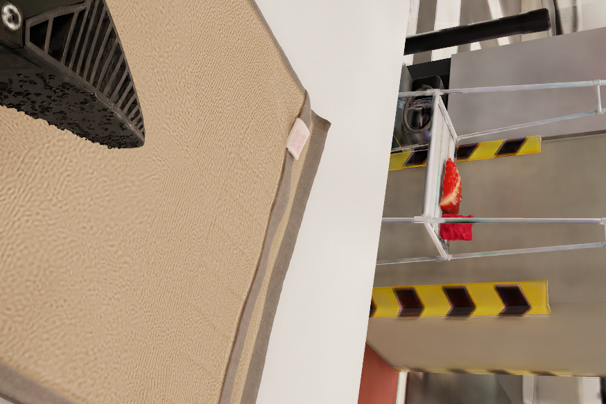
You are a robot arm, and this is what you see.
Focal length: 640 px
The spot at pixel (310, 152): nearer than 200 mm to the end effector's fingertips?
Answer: No
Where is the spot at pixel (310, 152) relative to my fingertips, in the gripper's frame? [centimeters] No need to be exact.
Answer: Left by 3 cm, up by 12 cm and forward by 35 cm
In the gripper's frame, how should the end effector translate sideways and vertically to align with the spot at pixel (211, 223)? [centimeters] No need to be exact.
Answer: Left by 6 cm and up by 4 cm
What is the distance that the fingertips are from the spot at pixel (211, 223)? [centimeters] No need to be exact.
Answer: Roughly 22 cm
